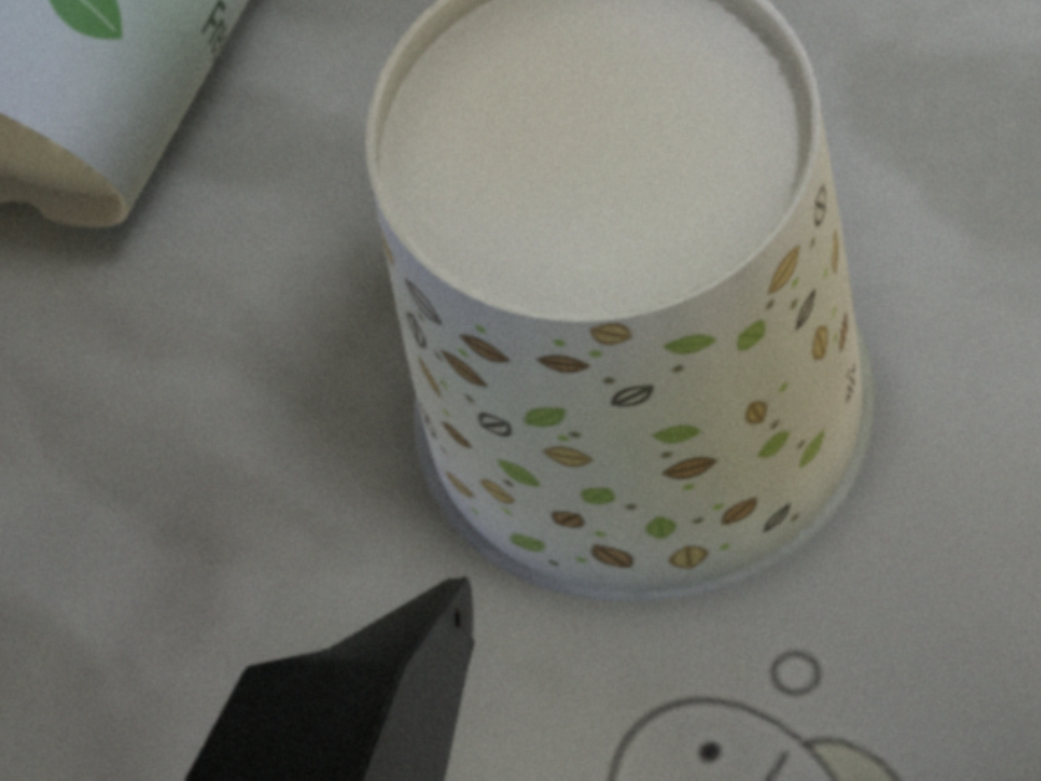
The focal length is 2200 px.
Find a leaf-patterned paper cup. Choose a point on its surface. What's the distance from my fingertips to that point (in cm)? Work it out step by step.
Where the fingertips would meet: at (893, 586), depth ≈ 21.2 cm
Leaf-patterned paper cup: at (588, 413), depth ≈ 26.5 cm
Forward = object depth − fingertip depth = 26.5 − 21.2 = 5.3 cm
Right of the fingertips ≈ -3.5 cm
Down from the fingertips ≈ -1.3 cm
Distance = √(forward² + right² + down²) = √(5.3² + (-3.5)² + (-1.3)²) = 6.5 cm
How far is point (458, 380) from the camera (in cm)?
27.0
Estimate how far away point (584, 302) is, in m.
0.255
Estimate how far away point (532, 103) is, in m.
0.268
